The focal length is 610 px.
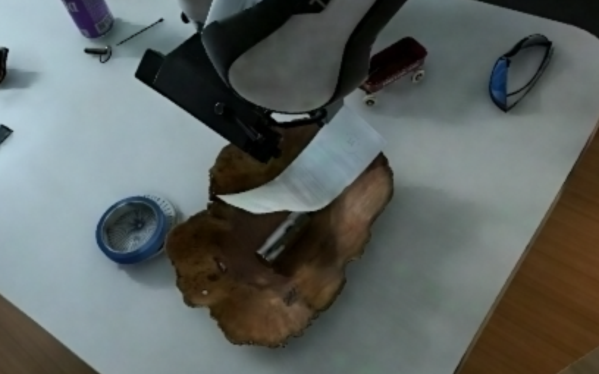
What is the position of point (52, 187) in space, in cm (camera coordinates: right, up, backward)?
(-37.0, 0.0, -89.6)

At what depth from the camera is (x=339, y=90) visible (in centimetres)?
35.2

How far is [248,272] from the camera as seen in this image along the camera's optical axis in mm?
745

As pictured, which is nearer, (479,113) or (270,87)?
(270,87)

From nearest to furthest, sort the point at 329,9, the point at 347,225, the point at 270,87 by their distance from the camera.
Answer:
the point at 329,9, the point at 270,87, the point at 347,225

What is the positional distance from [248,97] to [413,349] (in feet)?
1.377

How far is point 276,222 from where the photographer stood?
0.788 metres

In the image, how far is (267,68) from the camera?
33.4 cm

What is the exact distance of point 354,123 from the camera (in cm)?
76.4

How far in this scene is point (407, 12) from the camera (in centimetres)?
97.7

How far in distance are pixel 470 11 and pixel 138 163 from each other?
551mm

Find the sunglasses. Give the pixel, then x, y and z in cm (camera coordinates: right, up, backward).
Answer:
[496,82], at (26.2, 13.9, -84.1)

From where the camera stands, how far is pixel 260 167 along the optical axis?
2.657 ft

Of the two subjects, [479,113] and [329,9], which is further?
[479,113]

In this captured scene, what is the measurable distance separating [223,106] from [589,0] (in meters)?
1.005

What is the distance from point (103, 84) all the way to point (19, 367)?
3.052 feet

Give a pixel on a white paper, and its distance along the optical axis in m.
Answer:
[309, 179], 0.797 m

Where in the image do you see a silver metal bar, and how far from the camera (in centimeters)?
[281,242], 74.0 centimeters

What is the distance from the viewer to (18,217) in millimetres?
873

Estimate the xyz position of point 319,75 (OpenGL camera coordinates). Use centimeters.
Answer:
(1.0, 6.1, -33.7)

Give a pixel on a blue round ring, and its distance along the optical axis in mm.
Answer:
[150, 206], 814 mm
